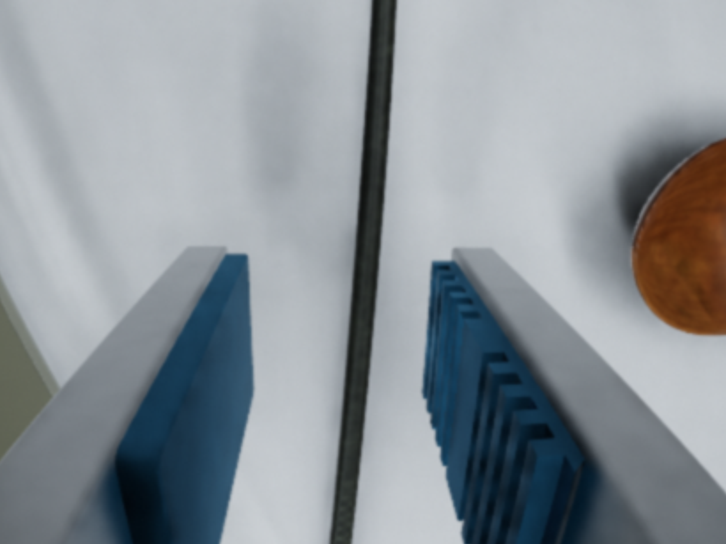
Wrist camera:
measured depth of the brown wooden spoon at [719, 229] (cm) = 11
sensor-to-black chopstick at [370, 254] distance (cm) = 11
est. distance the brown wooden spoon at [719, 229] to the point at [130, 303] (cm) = 13
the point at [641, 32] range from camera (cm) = 10
